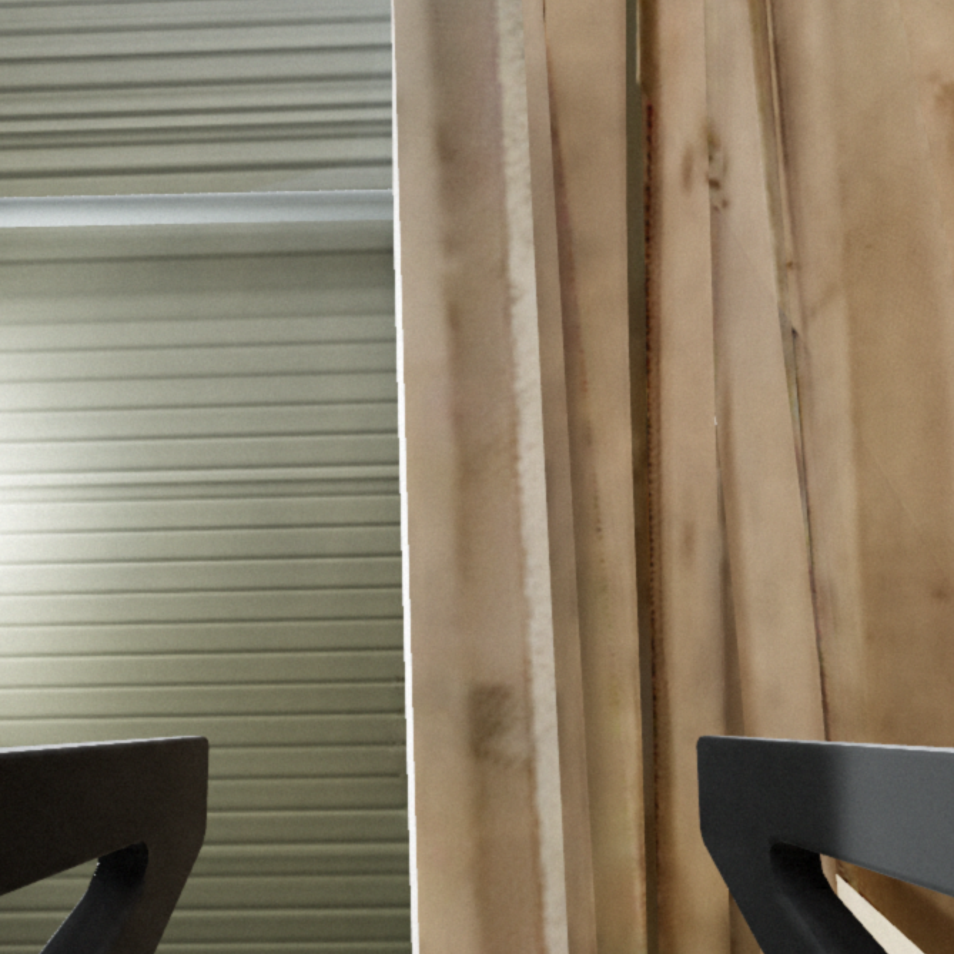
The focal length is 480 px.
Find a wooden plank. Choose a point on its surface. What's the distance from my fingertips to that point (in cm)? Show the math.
Where the fingertips would meet: at (453, 785), depth ≈ 6.9 cm
Wooden plank: at (462, 210), depth ≈ 8.3 cm
Forward = object depth − fingertip depth = 8.3 − 6.9 = 1.4 cm
Right of the fingertips ≈ 0.2 cm
Down from the fingertips ≈ -9.0 cm
Distance = √(forward² + right² + down²) = √(1.4² + 0.2² + (-9.0)²) = 9.1 cm
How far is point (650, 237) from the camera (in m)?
0.138
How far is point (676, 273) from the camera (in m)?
0.138
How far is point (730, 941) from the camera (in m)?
0.138
